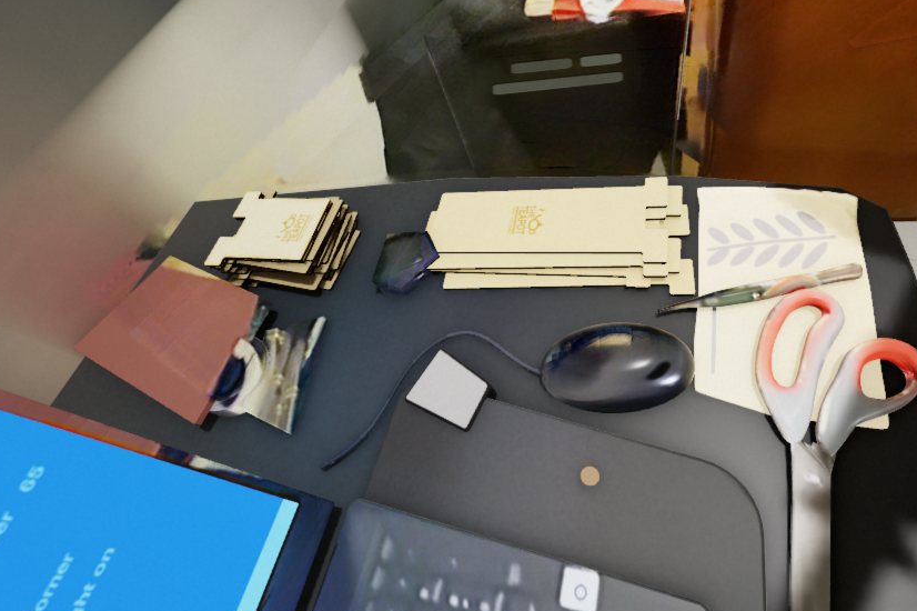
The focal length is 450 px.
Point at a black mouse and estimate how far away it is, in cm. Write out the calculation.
Pixel: (648, 364)
Edge pixels: (540, 367), (694, 367)
Size in the image = 694 - 540 = 154 px
Actual size: about 10.8 cm
Distance from the camera = focal length * actual size / size in the image = 450 * 10.8 / 154 = 31.6 cm
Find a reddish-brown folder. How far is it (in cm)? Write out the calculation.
Pixel: (184, 349)
Edge pixels: (136, 387), (206, 272)
Size in the image = sqrt((206 - 136)^2 + (387 - 272)^2) = 135 px
Actual size: about 12.1 cm
Distance from the camera = focal length * actual size / size in the image = 450 * 12.1 / 135 = 40.3 cm
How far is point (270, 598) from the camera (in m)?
0.266
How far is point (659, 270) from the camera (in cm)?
36.2
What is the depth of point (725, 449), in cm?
30.0
